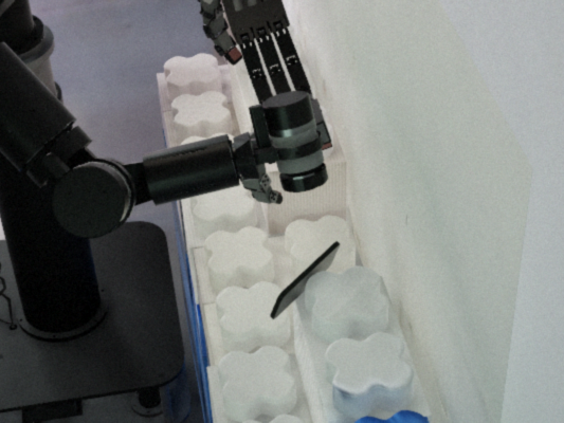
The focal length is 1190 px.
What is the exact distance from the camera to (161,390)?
2.493m

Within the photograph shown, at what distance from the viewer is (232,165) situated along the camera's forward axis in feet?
5.508

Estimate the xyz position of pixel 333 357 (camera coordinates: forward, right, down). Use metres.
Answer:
(1.751, 0.076, 0.216)

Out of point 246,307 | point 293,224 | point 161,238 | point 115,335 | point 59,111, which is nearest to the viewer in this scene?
point 59,111

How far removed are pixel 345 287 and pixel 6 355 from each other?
976mm

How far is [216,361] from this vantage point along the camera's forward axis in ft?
6.629

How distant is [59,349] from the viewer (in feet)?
8.345

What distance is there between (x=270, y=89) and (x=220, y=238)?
29.5 centimetres

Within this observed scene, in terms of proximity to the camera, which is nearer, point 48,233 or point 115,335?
point 48,233

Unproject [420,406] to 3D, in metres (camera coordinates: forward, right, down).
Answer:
(1.733, 0.202, 0.284)

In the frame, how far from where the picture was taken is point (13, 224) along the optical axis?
2380 mm

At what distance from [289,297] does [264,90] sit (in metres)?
0.509

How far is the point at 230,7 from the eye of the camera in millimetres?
2233

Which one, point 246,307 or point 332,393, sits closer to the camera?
point 332,393

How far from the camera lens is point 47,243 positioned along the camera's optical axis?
240.2 cm

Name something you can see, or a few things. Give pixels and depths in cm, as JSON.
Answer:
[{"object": "black phone", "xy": [298, 282], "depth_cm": 184.7}]

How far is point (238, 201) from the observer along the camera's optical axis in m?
2.265

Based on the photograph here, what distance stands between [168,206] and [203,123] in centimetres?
107.5
